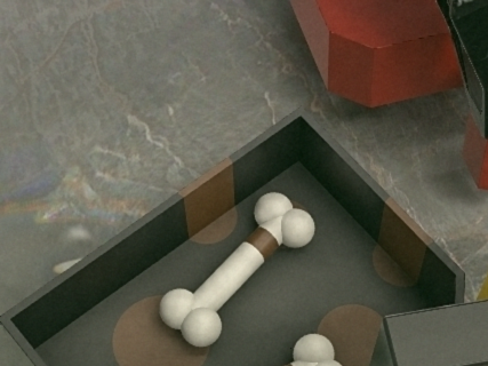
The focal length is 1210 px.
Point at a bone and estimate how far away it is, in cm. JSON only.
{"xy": [278, 220], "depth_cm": 42.5}
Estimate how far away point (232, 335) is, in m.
0.420
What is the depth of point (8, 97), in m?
0.535
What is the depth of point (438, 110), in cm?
53.7
